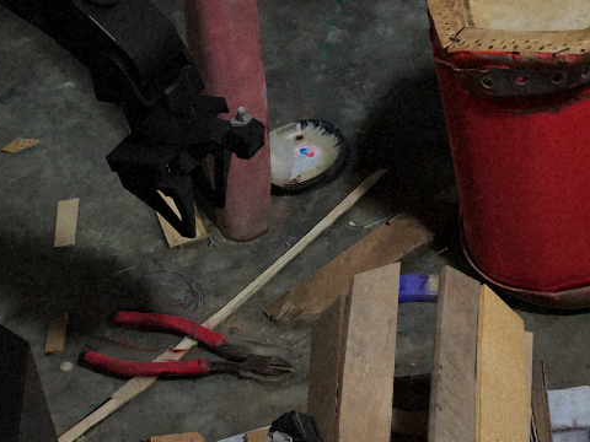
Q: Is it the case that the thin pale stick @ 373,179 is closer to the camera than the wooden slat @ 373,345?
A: No
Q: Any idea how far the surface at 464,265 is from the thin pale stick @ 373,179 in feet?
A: 0.5 ft
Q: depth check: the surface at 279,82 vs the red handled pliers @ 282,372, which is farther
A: The surface at 279,82
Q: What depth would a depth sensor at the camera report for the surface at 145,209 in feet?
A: 8.6 ft
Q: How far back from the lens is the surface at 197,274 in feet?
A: 8.3 ft
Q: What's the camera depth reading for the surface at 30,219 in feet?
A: 8.7 ft
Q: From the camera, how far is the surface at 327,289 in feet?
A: 8.1 ft
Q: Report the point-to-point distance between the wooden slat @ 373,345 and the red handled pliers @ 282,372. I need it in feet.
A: 1.3 ft
